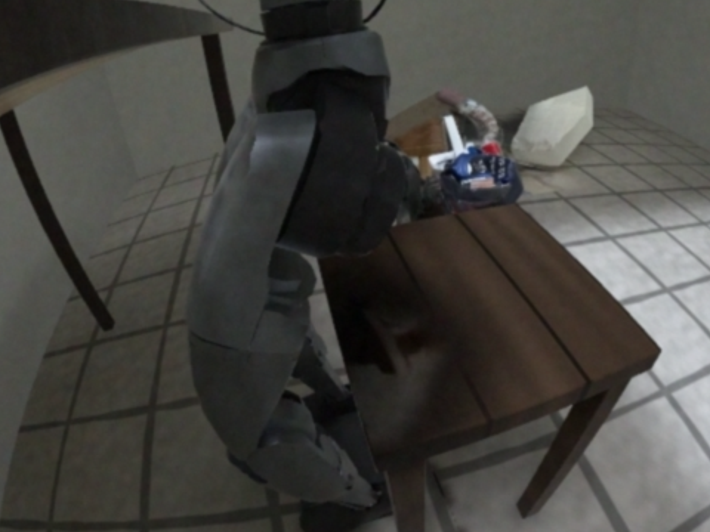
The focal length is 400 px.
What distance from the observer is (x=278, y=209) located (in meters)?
0.228

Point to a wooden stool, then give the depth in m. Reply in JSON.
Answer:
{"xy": [496, 352], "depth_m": 0.322}

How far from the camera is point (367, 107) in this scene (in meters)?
0.279

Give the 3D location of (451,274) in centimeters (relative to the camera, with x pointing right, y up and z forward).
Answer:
(10.4, -0.8, 41.6)

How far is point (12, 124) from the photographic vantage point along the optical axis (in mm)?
760

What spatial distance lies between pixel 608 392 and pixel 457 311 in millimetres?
182

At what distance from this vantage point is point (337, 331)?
1.208 feet

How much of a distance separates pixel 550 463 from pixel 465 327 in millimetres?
300

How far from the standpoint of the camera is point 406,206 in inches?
51.72

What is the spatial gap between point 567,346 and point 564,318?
3.7 cm

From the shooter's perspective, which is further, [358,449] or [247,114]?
[358,449]

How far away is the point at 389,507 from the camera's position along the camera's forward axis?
61.6 cm

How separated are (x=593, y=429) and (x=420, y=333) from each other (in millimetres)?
260

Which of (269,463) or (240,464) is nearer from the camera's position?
(269,463)

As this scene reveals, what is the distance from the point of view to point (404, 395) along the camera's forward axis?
301 mm

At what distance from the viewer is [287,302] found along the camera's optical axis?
0.277 metres

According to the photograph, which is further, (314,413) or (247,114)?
(314,413)

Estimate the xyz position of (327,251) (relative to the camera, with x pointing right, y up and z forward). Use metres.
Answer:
(-0.018, 0.009, 0.260)
